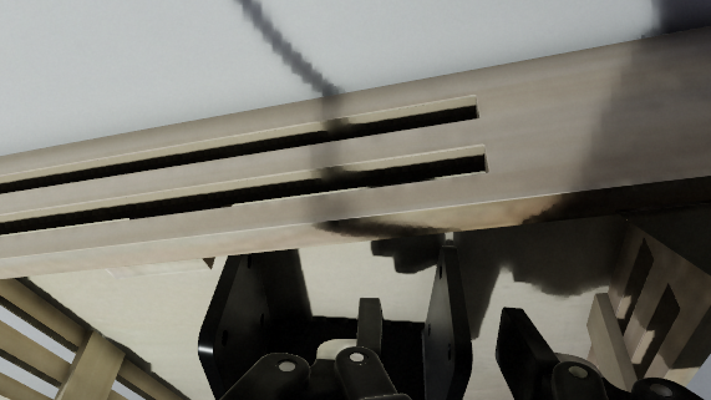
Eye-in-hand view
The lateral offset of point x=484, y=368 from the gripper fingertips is 0.045 m right.
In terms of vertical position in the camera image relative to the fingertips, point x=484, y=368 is further down.
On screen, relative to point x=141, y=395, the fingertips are higher.
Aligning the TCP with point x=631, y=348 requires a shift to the right.
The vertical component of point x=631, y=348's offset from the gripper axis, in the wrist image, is 0.016 m down.
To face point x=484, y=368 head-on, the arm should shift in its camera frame down.
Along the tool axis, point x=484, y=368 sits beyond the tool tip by 0.087 m.
